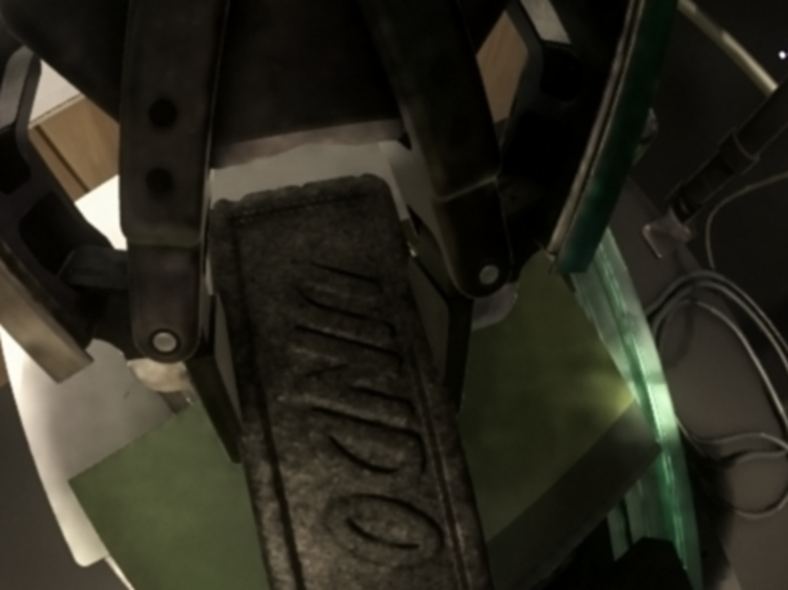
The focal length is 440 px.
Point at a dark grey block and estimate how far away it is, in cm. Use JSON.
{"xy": [310, 284], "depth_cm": 10.5}
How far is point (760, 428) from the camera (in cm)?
21.5
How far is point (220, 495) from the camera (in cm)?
14.2
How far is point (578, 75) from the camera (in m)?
0.077
